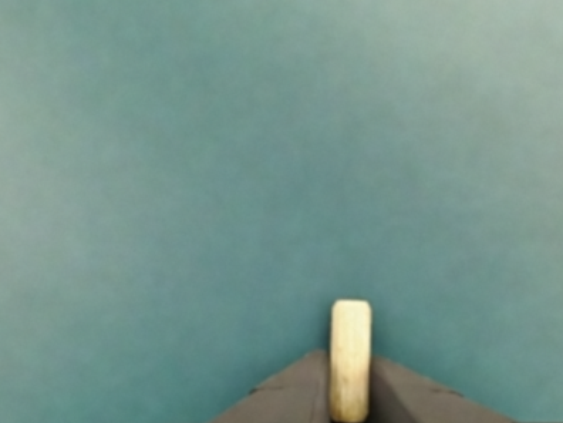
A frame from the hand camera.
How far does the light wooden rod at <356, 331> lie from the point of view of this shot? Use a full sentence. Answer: The camera sees the light wooden rod at <356, 331> at a depth of 12.0 cm.
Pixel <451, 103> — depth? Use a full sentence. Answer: The depth at pixel <451, 103> is 13.7 cm.
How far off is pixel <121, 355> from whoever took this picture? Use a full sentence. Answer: The z-distance from the camera to pixel <121, 355> is 12.9 cm.
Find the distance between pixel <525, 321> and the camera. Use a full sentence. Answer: Pixel <525, 321> has a depth from the camera of 12.6 cm.
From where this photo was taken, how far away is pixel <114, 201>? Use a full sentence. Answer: Looking through the camera, pixel <114, 201> is about 13.6 cm away.
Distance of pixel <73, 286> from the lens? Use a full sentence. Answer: The distance from the camera to pixel <73, 286> is 13.3 cm.
